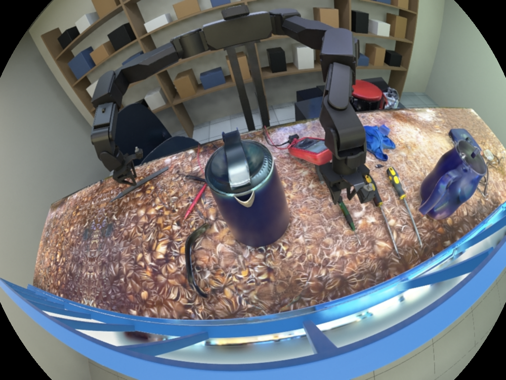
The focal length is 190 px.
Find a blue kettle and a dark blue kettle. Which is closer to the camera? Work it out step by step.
Blue kettle: at (457, 163), depth ≈ 25.1 cm
Dark blue kettle: at (231, 179), depth ≈ 28.6 cm
Comparison: 25.1 < 28.6
Answer: blue kettle
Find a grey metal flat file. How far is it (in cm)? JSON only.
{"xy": [125, 193], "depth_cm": 65.1}
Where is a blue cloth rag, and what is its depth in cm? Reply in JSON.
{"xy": [380, 138], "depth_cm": 51.6}
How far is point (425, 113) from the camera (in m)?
0.60
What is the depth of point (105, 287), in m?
0.45
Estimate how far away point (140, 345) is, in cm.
15.3
